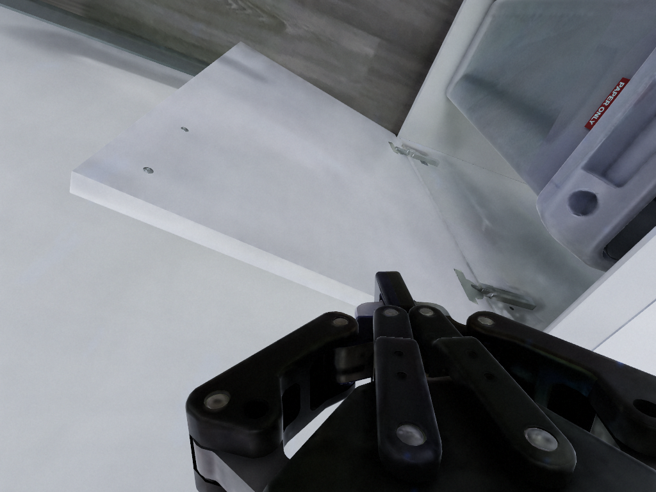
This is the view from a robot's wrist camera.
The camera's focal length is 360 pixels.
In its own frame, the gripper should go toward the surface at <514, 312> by 8.4 inches to the right and 6.0 inches down.
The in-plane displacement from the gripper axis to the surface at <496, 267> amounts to 9.1 inches to the right and 5.1 inches down.
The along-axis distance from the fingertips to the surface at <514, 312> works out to 9.7 inches.
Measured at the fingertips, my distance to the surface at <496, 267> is 17.1 inches.
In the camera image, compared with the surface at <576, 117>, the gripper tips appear lower.
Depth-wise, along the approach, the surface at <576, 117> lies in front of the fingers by 12.6 inches.
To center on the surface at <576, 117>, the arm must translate right.
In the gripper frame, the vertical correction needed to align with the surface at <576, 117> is 3.3 inches up.
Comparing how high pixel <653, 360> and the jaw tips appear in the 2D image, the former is lower.
